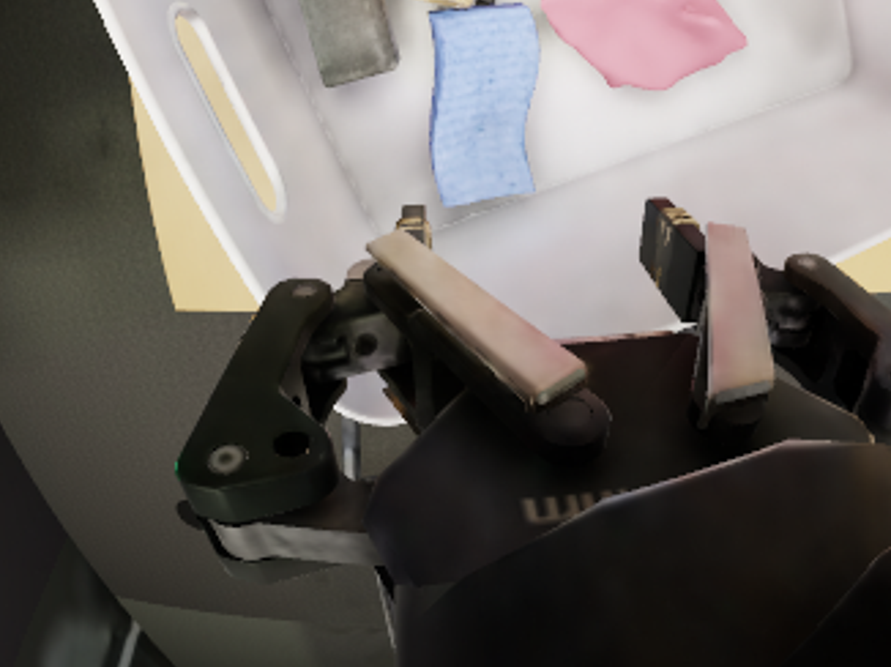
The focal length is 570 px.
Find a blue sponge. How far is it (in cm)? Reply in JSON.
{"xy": [498, 102], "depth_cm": 31.0}
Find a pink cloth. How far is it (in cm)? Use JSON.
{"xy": [643, 6], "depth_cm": 28.0}
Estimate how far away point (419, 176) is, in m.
0.351
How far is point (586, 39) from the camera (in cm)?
30.5
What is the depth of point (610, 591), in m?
0.037
